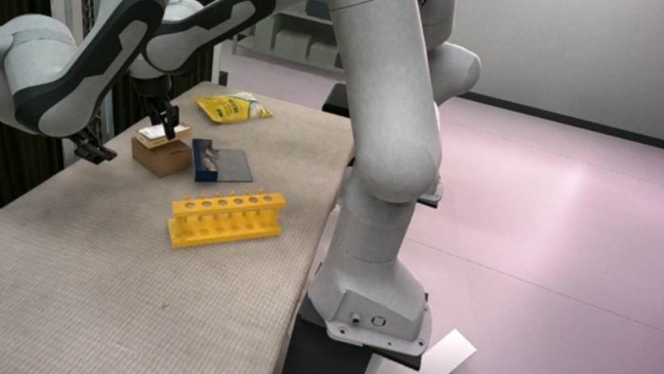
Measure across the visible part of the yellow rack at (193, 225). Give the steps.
Physical size ≈ 22.1 cm
Opposite edges: (167, 222), (279, 209)
Size in pixels = √((279 − 167)² + (222 − 209)²) = 113 px
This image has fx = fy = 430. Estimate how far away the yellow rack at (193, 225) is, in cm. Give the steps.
Distance = focal length × physical size / size in pixels = 430 × 22.1 / 113 = 84.1 cm
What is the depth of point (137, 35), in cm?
53.8
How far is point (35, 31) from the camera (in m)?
0.57
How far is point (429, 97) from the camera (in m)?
0.53
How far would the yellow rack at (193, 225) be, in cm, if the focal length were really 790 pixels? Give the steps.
Distance = focal length × physical size / size in pixels = 790 × 22.1 / 113 = 154.5 cm
